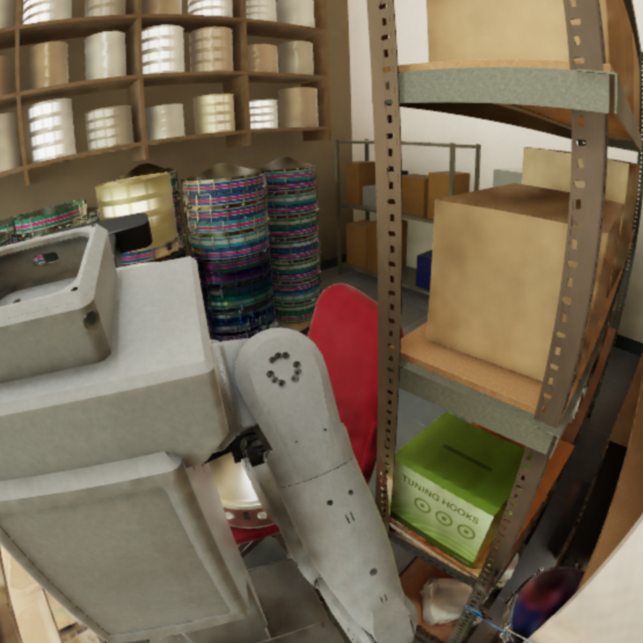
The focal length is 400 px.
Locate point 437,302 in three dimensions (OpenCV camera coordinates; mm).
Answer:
(171, -27, 572)

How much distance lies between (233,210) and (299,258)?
2.167ft

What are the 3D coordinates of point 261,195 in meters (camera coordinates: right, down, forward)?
(-0.335, -0.695, 2.105)

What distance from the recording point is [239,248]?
2.11 metres

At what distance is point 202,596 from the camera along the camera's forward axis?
0.32 meters

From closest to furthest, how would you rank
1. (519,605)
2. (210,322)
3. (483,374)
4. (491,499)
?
(483,374) < (491,499) < (519,605) < (210,322)

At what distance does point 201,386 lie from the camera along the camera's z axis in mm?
237

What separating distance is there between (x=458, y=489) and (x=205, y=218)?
184.1 cm

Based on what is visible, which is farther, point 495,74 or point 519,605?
point 519,605

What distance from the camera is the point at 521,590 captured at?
32.70 inches

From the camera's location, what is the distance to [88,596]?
268 millimetres

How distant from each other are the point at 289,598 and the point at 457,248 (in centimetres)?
100.2

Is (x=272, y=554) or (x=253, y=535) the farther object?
(x=272, y=554)

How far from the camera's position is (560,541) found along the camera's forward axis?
1.19 metres

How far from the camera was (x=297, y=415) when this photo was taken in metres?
0.48

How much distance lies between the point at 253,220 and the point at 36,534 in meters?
2.01

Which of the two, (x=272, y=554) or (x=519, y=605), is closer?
(x=519, y=605)

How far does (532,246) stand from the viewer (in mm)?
437

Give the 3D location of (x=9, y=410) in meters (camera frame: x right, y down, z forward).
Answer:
(-0.195, 0.057, 0.192)

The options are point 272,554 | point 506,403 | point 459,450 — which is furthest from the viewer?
point 272,554

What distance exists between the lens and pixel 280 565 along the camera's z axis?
102.4 cm

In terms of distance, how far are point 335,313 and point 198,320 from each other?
2.847 feet

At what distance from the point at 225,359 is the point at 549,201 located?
0.54 meters
